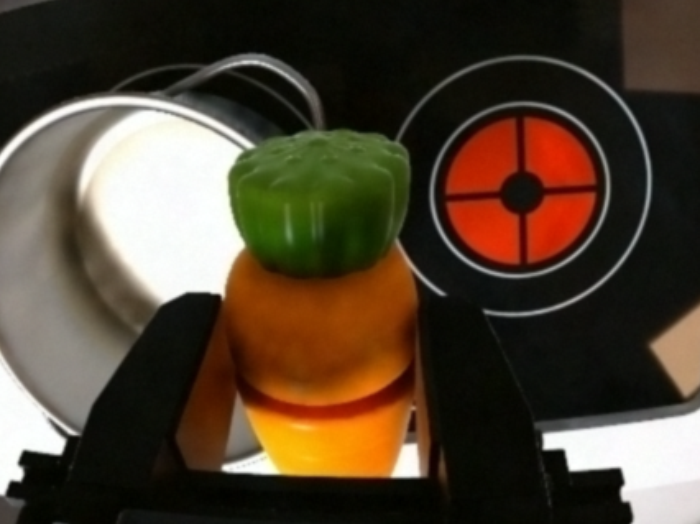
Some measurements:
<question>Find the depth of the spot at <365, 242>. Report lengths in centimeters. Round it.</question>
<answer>About 10 cm</answer>
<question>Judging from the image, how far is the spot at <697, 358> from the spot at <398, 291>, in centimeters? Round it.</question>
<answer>About 17 cm</answer>
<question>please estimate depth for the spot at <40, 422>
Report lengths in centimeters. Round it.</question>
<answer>About 27 cm</answer>
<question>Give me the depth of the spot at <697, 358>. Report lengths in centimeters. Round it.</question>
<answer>About 22 cm</answer>
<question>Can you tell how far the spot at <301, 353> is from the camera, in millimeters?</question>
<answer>About 106 mm</answer>
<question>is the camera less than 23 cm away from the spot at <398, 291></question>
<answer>Yes</answer>
